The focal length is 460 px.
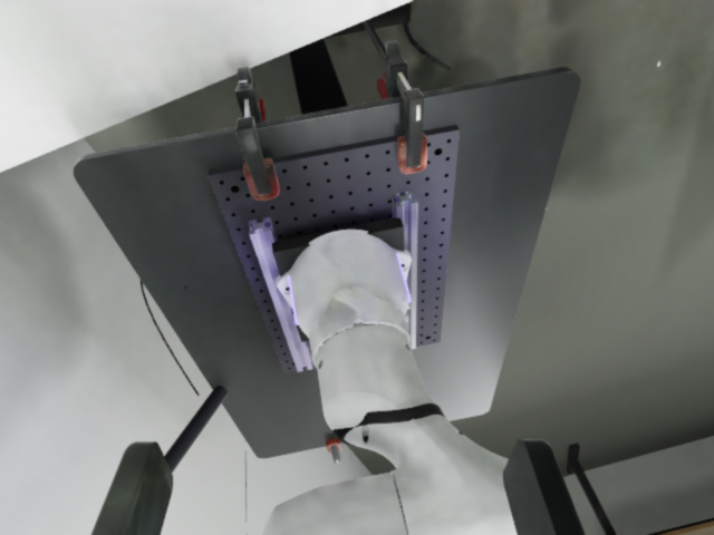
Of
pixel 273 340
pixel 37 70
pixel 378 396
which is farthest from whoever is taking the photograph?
pixel 273 340

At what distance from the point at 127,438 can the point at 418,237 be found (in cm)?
81.2

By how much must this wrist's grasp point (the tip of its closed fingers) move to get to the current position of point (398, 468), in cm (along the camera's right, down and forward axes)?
(4.3, 14.4, 29.5)

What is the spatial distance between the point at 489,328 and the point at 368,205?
43.0 cm

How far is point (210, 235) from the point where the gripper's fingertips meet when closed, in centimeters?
53.3

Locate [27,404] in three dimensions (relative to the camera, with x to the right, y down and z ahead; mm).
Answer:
(-583, 242, 788)

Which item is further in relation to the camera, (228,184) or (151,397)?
(151,397)

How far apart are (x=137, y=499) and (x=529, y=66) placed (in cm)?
147.8

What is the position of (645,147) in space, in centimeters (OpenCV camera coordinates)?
(99.6, -41.5, 162.1)

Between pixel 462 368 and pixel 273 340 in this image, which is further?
pixel 462 368

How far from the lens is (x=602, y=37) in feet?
4.276

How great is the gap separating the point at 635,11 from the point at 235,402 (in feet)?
4.717

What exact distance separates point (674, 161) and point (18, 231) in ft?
6.605

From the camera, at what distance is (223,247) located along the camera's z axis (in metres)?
0.633

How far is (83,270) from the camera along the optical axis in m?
1.046

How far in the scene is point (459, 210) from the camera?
663mm

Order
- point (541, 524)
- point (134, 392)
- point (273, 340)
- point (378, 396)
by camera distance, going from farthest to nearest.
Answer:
point (134, 392), point (273, 340), point (378, 396), point (541, 524)

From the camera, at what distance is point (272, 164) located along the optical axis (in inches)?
20.30

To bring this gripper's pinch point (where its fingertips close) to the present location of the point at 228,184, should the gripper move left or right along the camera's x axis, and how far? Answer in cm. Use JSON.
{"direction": "left", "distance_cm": 15.1}

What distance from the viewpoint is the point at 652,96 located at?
147.5 centimetres

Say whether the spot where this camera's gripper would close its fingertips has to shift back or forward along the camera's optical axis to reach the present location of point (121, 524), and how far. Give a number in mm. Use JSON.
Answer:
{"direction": "back", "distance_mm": 34}

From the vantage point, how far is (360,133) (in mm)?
545

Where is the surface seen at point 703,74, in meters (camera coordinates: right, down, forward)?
(1.067, -0.597, 1.452)

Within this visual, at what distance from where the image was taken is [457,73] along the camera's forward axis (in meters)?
1.297

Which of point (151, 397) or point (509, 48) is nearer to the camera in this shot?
point (151, 397)

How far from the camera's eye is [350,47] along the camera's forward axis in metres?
1.190

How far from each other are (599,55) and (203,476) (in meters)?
1.635
